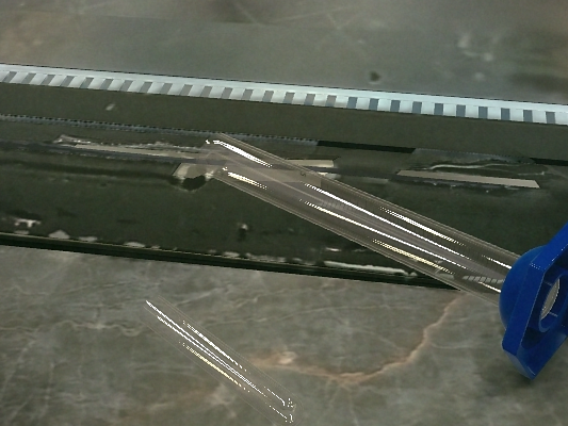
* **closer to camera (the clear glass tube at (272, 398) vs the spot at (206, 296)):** The clear glass tube at (272, 398).
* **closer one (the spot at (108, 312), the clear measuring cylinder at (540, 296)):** The clear measuring cylinder at (540, 296).
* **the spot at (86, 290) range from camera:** 33.4cm.
